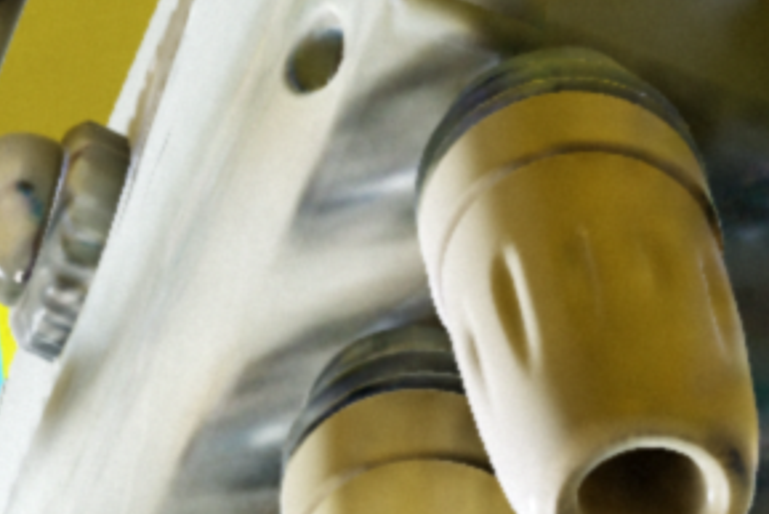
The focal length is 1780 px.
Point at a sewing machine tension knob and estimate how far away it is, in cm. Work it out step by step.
Location: (655, 486)
Endpoints: (463, 384), (731, 294)
Size in pixels = sqrt((731 - 463)**2 + (384 - 294)**2) = 283 px
Actual size ~ 1.9 cm
Depth = focal length * actual size / size in pixels = 1780 * 1.9 / 283 = 12.0 cm
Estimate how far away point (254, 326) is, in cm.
15.2
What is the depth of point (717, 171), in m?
0.149
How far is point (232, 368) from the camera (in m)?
0.154
